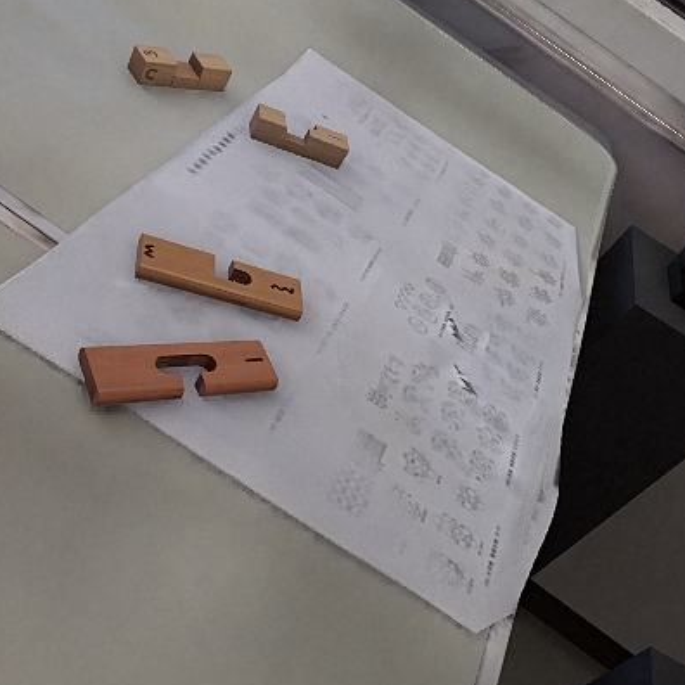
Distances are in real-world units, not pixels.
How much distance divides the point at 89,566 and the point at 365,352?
200mm

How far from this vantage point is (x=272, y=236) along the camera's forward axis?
0.484m

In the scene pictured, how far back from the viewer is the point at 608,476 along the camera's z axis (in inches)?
30.58

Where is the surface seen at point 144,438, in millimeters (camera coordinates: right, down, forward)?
(-84, 41, 351)

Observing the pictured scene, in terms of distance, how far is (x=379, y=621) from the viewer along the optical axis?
346mm

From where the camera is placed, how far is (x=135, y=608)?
0.987 feet

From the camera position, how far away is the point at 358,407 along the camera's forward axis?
16.63 inches

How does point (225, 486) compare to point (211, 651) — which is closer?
point (211, 651)

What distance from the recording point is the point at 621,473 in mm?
770

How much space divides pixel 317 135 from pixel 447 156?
0.510 ft

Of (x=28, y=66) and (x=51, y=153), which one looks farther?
(x=28, y=66)

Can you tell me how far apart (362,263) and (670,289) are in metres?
0.341

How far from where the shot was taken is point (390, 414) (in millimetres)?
430

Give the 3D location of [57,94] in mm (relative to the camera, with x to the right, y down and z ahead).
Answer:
(-167, -146, 480)

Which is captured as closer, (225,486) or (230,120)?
(225,486)

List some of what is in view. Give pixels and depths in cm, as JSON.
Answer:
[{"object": "white printed sheet", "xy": [377, 251], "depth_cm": 52.6}, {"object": "light wooden burr block", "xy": [163, 63], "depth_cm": 52.2}, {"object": "brown slotted wooden stick", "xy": [239, 371], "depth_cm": 38.7}]

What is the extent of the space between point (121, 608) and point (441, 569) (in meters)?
0.148

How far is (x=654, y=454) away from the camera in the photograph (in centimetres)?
74.7
